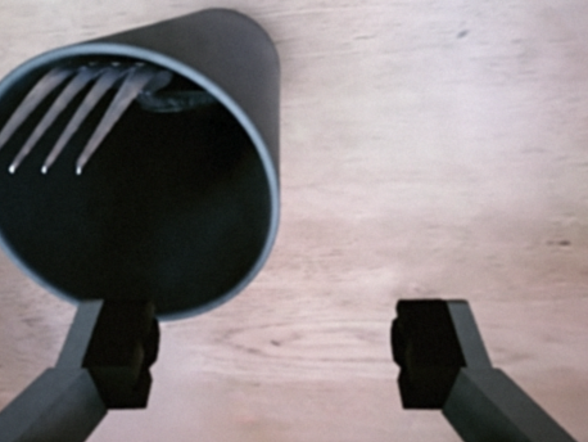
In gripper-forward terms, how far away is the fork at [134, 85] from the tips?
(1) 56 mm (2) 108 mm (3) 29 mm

3

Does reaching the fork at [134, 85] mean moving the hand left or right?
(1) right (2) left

2

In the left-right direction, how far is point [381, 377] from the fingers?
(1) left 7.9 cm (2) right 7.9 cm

2

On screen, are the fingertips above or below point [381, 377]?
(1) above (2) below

1

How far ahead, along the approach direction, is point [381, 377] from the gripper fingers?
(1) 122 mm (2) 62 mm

1

